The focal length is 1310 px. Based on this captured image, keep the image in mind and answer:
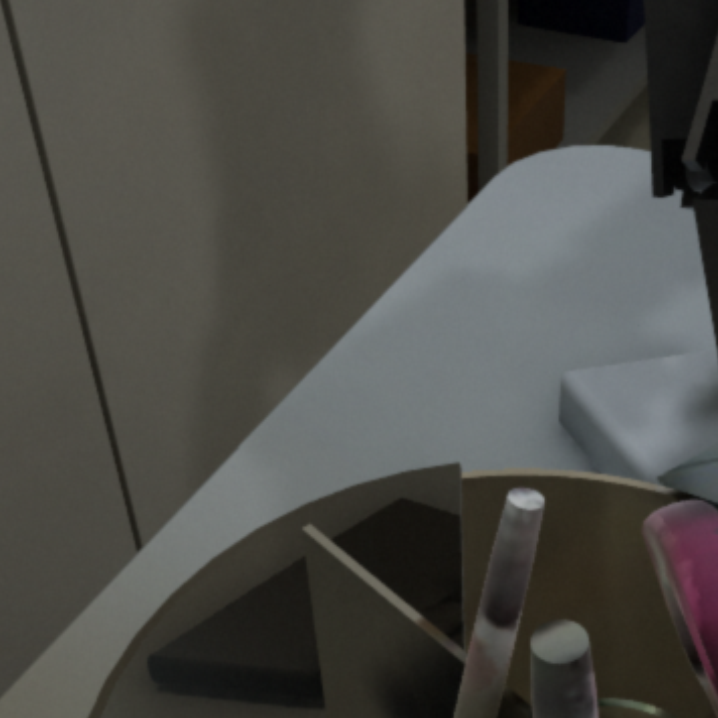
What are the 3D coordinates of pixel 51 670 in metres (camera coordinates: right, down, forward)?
(-0.090, 0.091, 0.382)

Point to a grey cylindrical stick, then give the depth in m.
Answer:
(569,668), 0.165 m

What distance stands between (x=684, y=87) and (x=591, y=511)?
119 mm

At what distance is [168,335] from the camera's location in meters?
1.000

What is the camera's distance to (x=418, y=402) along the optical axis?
47.5 cm

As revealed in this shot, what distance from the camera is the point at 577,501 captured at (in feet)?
0.866

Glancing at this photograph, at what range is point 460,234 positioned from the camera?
0.569 m

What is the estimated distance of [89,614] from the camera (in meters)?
0.400

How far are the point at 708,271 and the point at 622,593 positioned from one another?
0.259ft

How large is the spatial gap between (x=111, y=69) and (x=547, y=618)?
668mm

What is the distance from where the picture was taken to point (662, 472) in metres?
0.401

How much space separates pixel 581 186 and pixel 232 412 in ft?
1.856

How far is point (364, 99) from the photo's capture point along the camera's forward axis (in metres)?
1.182

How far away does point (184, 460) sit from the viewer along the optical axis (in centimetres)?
106.0

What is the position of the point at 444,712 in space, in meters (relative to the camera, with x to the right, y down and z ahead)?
(0.016, 0.066, 0.237)
